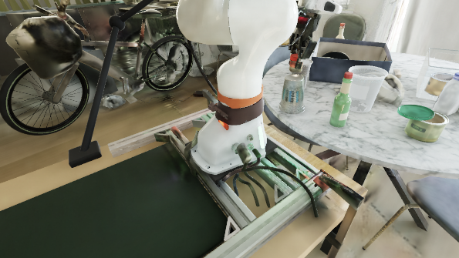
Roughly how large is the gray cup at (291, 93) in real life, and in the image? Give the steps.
True size ~ 14.5 cm
Edge pixels: (291, 73), (291, 114)
Apparent size = 114 - 73 = 41 px
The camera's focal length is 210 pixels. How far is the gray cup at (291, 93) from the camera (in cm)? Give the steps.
Distance from the camera = focal length * true size / apparent size = 210 * 14.5 / 41 = 74.3 cm
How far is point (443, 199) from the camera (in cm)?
77.7
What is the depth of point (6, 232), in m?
0.445
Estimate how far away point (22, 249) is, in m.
0.415
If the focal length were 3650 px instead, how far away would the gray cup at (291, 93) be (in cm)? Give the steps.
Distance from the camera = focal length * true size / apparent size = 3650 * 14.5 / 41 = 1290.9 cm
